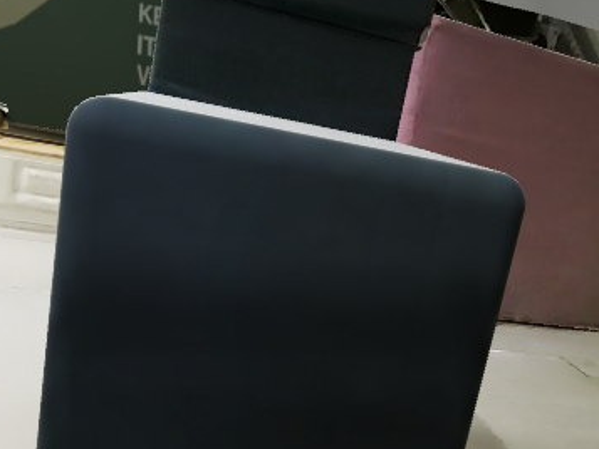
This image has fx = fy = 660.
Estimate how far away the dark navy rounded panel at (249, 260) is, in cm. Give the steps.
True size ≈ 38.7 cm
Edge pixels: (55, 242), (506, 284)
Apparent size = √((506 − 55)² + (284 − 242)²) = 453 px
Depth = focal length × true size ÷ apparent size = 660 × 38.7 ÷ 453 = 56.4 cm
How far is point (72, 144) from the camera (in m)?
0.50
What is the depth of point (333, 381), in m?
0.60
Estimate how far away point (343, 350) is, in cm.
59.2
